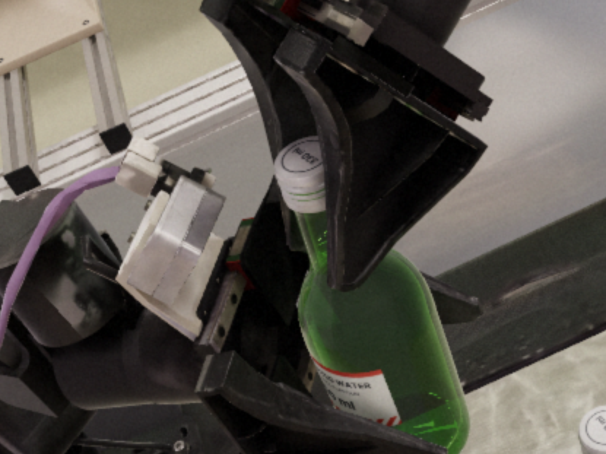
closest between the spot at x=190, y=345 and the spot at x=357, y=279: The spot at x=357, y=279
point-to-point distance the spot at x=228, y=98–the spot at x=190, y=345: 71.5 centimeters
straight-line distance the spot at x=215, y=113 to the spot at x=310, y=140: 76.6 centimeters
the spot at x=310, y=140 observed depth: 46.0 centimeters
